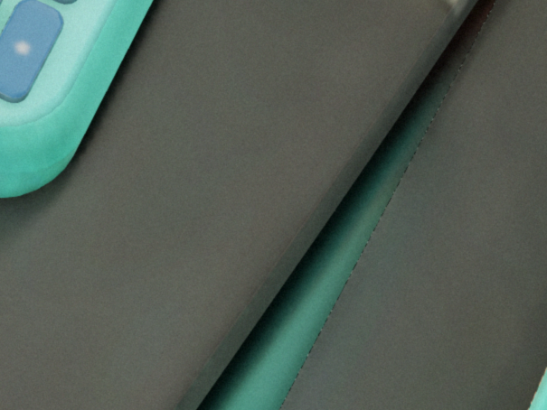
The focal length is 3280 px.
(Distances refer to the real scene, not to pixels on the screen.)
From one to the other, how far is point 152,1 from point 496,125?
0.162 ft

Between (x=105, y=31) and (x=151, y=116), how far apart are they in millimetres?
16

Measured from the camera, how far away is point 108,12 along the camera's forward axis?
0.419 metres

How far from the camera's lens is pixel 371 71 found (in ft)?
1.418

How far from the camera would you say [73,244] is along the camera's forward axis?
0.421 meters

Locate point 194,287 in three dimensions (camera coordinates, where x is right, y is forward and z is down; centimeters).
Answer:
(-1.0, 41.7, 1.1)

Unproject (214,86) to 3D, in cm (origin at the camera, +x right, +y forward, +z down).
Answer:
(-0.8, 43.2, -1.6)

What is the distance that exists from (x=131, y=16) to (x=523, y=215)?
0.058 meters

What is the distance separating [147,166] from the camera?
16.78 inches

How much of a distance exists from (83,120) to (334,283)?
0.042m

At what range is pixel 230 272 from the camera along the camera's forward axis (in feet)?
1.370

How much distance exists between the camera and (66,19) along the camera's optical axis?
417mm

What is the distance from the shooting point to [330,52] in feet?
1.424

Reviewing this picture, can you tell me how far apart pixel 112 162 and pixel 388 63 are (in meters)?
0.039

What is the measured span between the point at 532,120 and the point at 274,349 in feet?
0.154

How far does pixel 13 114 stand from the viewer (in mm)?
410

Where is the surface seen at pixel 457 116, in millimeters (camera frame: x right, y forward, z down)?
(25, 442, -12)

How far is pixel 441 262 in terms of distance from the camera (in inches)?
16.93
